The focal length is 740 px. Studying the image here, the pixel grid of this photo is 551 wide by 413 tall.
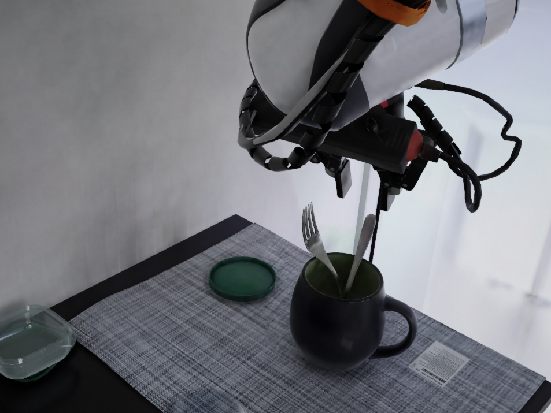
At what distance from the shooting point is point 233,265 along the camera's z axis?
978mm

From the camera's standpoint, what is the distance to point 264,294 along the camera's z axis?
36.45 inches

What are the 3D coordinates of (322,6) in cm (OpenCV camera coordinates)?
(2.5, -10.5, 38.8)

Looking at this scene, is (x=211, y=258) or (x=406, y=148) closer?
(x=406, y=148)

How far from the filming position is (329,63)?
0.410 metres

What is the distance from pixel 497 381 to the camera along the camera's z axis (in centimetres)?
82.2

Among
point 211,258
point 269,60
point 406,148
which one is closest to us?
point 269,60

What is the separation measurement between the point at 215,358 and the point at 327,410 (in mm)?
141

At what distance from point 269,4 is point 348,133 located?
0.157m

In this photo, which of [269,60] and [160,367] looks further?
[160,367]

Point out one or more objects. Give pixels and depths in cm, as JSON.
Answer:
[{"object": "fork", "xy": [318, 250], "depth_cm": 81.6}, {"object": "dark mug", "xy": [349, 332], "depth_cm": 76.4}, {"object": "small food container", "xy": [17, 332], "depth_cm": 83.3}, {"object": "round green disc", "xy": [229, 284], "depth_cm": 94.3}, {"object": "spoon", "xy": [367, 232], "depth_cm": 81.8}]

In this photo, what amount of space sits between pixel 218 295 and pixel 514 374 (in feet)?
1.177

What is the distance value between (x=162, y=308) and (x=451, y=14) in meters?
0.564

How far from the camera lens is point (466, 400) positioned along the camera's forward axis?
0.794 meters

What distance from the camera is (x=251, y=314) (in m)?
0.897

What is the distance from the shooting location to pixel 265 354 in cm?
83.8

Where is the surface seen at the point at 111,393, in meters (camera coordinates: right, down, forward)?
(-0.171, 0.196, 0.775)

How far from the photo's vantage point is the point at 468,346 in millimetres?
869
